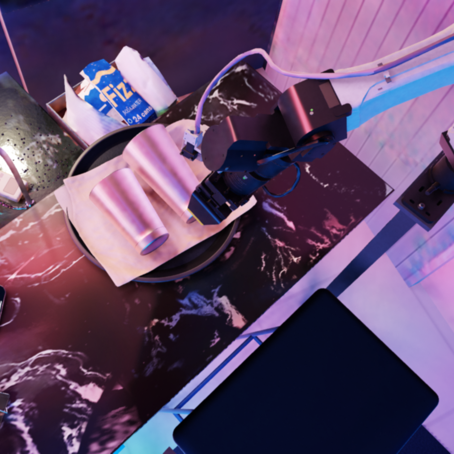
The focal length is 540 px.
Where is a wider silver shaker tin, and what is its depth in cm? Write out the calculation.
Location: (173, 180)
Opposite edges: (153, 190), (184, 159)
Size in the image = sqrt((184 - 153)**2 + (190 - 159)**2) = 44 px
Real size ~ 7.6 cm
Depth = focal length * real size / size in the image = 540 * 7.6 / 44 = 93.3 cm
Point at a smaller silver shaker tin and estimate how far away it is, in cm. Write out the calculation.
Location: (128, 195)
Opposite edges: (105, 176), (154, 250)
Size in the image = sqrt((154 - 105)**2 + (250 - 176)**2) = 89 px
Real size ~ 15.0 cm
Depth = focal length * real size / size in the image = 540 * 15.0 / 89 = 91.0 cm
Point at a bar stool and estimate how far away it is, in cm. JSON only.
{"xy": [279, 387], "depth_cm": 117.3}
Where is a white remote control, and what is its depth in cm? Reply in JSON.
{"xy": [1, 187], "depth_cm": 105.3}
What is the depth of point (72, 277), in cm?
91.5
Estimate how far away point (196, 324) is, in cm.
89.3
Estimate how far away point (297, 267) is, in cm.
94.3
